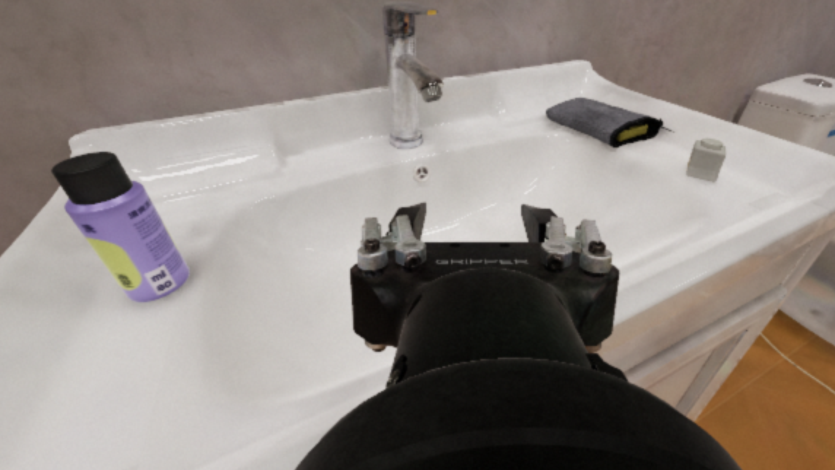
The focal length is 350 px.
Which of the two, the tap lever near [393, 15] or the purple bottle near [146, 262], is closer to the fingers of the gripper?
a. the tap lever b. the purple bottle
-> b
Should the TCP slide left or right to align with the gray cloth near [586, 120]?
a. right b. left
-> a
Based on the wrist camera, what up or down move of the end effector aligns it with the gray cloth?
a. 3.9 centimeters down b. 3.9 centimeters up
-> b
Measure the gap from the fingertips to the pale gray block.
a. 35.2 centimeters b. 71.4 centimeters
-> a
Tell me whether the point at [663, 272] is above or below the gripper axis in the wrist view, and how far.
a. 5.9 centimeters down b. 5.9 centimeters up
-> a
